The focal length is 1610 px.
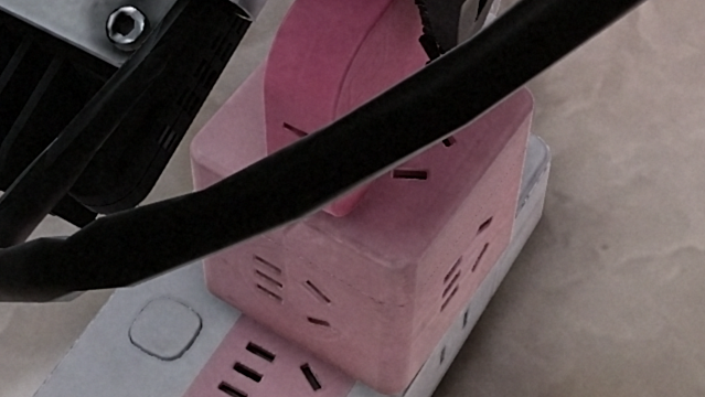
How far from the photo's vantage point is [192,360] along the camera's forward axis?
15.61 inches

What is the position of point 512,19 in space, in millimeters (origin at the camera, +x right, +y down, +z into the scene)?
(11, -12, 107)

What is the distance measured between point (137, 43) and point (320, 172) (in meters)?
0.09

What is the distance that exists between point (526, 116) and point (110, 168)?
0.17 meters

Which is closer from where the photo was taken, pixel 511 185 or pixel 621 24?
pixel 511 185

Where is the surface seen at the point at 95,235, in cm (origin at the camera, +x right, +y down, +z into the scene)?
(-2.0, 0.3, 12.8)

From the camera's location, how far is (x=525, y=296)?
444mm

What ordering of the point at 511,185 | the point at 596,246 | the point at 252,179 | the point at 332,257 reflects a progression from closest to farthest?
the point at 252,179, the point at 332,257, the point at 511,185, the point at 596,246

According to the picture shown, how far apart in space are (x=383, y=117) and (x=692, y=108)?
38.5cm

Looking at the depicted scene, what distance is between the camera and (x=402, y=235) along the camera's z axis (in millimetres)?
347

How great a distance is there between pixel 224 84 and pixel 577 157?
0.11 m

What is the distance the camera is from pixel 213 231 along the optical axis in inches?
4.77

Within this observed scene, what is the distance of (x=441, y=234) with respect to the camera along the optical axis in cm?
35.1

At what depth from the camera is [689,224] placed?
0.46 meters

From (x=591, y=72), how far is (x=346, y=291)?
159mm

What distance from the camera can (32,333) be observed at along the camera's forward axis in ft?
1.43

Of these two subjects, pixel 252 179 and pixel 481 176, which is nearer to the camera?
pixel 252 179

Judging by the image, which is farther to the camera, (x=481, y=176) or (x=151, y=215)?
(x=481, y=176)

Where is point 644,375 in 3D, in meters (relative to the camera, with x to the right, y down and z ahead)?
(0.078, 0.047, 0.431)

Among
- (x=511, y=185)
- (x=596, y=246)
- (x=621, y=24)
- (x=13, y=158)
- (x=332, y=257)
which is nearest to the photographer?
(x=13, y=158)

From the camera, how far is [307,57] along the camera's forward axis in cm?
30.6

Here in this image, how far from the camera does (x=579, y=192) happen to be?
0.46 m

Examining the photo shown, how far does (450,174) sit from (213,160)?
0.173 ft
